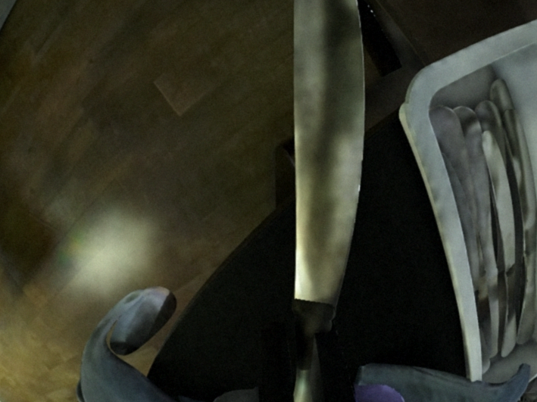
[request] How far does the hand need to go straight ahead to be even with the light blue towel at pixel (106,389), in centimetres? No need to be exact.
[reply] 6 centimetres.
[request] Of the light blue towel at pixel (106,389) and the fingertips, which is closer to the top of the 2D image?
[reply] The fingertips.
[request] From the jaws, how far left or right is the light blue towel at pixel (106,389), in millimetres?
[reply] Left 143 millimetres.
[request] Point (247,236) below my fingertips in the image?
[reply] No.
